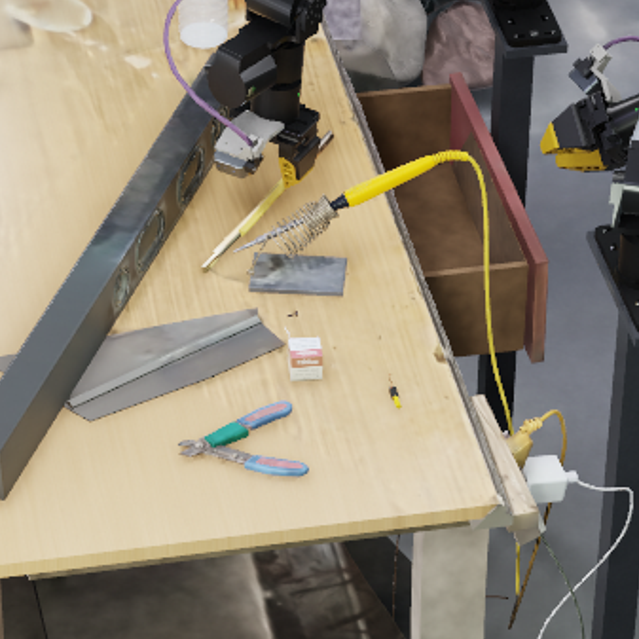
### how about the soldering iron stand at (294,268), is it farther than 9 feet from the camera
Yep.

### From the camera, how far is the yellow handled screwdriver at (234,237)? Use a full sentence.
Along the camera's viewing axis, the yellow handled screwdriver at (234,237) is 13.5 feet out.

### Find the distance between the grey metal plate at (241,334) and the camera. Use a full sentence.
The distance between the lens and the grey metal plate at (241,334) is 13.0 feet.

### Where along the depth axis is point (177,344), counting from the camera? Use a full sentence.
Point (177,344) lies at roughly 13.0 feet from the camera.

